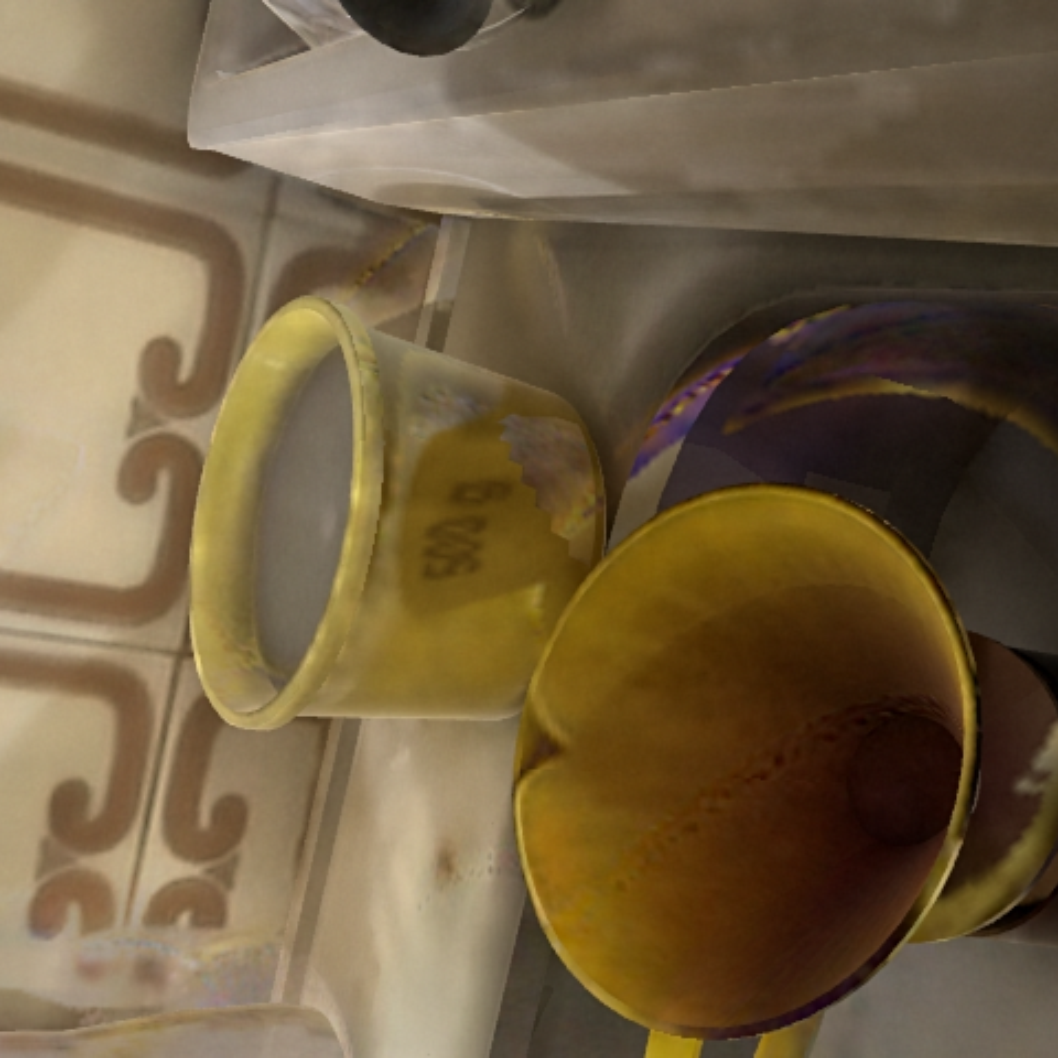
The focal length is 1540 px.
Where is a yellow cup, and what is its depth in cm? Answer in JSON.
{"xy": [400, 556], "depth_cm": 37.3}
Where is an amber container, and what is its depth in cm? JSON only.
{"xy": [893, 765], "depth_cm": 38.8}
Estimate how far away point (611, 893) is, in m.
0.37
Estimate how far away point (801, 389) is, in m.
0.44
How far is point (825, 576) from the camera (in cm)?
35.5
